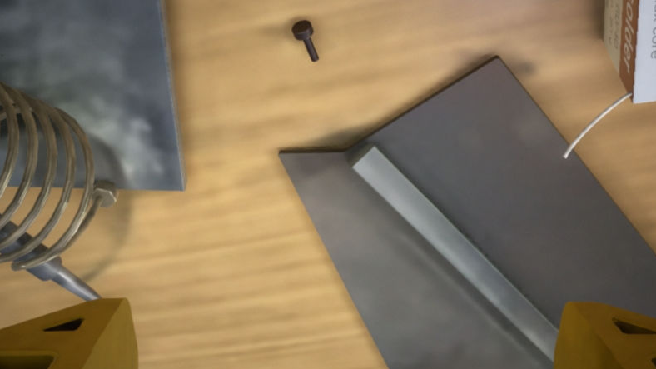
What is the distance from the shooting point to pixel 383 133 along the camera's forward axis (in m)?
0.265

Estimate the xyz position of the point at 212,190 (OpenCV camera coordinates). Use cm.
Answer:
(-3.9, 0.2, 28.4)

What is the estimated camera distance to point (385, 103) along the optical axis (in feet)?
0.858

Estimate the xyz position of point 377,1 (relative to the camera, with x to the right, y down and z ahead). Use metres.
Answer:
(0.014, -0.052, 0.240)

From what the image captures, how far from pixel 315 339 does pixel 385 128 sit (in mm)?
106

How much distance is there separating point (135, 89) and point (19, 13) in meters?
0.038

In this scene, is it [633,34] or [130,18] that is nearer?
[633,34]

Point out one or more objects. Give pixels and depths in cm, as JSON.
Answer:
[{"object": "small black fastener", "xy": [299, 30], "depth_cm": 24.0}, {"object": "soldering iron stand", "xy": [43, 46], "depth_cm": 24.2}]

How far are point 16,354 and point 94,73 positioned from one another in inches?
6.15

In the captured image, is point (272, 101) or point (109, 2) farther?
point (272, 101)

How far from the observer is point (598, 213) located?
0.283 metres

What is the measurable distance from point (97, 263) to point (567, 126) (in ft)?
0.562

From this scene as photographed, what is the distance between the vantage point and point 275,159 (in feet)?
0.905

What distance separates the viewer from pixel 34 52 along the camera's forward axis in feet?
0.800

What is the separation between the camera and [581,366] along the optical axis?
11.8 centimetres

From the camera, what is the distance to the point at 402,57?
0.251 metres

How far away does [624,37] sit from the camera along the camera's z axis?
0.717 feet

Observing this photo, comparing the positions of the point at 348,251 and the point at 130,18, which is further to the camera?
the point at 348,251
